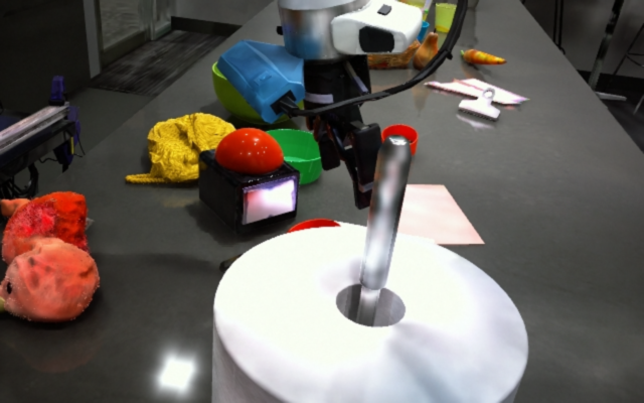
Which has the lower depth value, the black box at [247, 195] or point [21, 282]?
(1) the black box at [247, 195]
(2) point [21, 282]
(2) point [21, 282]

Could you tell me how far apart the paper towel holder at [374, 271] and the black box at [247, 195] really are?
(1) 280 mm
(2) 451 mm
(2) 451 mm

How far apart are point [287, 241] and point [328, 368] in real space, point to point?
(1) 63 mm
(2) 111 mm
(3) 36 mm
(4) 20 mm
(2) 111 mm

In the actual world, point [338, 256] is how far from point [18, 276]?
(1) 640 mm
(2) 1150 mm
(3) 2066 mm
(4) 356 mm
(4) 356 mm

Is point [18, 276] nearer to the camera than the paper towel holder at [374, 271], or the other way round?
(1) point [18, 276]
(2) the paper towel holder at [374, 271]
(2) the paper towel holder at [374, 271]

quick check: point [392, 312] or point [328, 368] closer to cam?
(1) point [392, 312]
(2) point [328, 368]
(2) point [328, 368]

